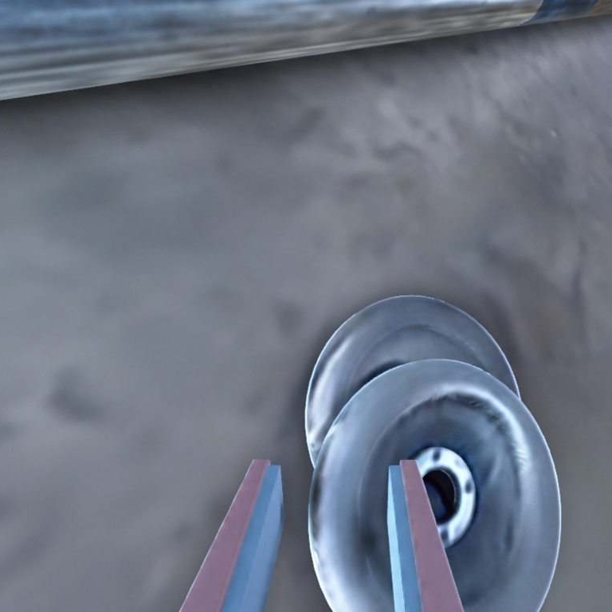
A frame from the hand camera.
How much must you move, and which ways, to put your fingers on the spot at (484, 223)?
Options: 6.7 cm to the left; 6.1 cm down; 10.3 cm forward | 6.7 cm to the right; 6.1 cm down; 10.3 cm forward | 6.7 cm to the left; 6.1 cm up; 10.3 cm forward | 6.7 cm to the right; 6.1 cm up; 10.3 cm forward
6.7 cm to the right; 6.1 cm up; 10.3 cm forward

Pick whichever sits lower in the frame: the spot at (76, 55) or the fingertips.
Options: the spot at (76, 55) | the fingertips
the fingertips

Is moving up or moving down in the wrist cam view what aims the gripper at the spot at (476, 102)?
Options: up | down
up

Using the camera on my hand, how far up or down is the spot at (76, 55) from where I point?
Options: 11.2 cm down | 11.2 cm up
11.2 cm up

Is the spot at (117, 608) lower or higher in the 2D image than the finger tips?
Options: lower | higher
lower

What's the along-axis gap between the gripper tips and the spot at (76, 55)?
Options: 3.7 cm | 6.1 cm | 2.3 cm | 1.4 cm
3.7 cm

